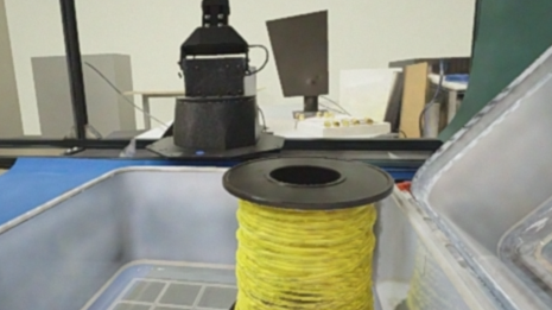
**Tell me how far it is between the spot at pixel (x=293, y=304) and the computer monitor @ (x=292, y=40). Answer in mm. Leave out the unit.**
1238

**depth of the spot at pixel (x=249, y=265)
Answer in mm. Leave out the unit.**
161

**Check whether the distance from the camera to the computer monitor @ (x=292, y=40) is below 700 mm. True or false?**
False

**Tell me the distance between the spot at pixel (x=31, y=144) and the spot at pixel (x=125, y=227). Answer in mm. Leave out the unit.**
631

